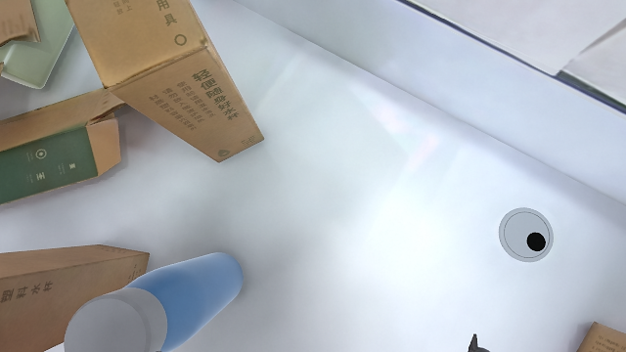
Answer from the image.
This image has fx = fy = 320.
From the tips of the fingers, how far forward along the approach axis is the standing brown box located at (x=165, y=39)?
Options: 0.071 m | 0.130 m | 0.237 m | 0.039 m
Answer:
0.130 m
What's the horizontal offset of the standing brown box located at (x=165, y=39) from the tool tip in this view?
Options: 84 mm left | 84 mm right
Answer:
84 mm left
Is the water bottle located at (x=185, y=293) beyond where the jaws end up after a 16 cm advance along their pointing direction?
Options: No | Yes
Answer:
No
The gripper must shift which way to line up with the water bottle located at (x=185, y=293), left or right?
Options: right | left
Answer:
left
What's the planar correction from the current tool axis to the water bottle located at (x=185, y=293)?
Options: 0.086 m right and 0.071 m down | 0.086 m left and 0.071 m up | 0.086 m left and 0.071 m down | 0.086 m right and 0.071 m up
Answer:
0.086 m left and 0.071 m down
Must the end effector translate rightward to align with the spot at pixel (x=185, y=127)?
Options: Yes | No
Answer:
No
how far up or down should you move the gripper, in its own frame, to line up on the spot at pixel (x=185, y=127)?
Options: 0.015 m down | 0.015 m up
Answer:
0.015 m up
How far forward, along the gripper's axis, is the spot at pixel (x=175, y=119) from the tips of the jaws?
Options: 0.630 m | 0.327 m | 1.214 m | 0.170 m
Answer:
0.170 m
